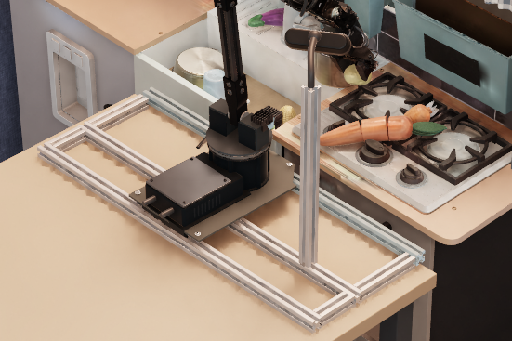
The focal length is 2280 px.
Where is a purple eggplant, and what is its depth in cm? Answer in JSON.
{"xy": [274, 18], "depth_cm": 379.4}
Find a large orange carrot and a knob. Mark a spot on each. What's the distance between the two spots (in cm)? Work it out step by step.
Large orange carrot: pixel (371, 125), depth ≈ 349.8 cm
Knob: pixel (381, 150), depth ≈ 348.0 cm
Offset across the image ≈ 4.1 cm
Depth offset = 349.8 − 348.0 = 1.8 cm
Total distance = √(offset across the image² + depth offset²) = √(4.1² + 1.8²) = 4.5 cm
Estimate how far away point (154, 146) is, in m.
3.56
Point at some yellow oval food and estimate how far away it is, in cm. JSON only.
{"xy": [353, 78], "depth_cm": 356.9}
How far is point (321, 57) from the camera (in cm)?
364.0
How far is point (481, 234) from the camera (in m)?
3.50
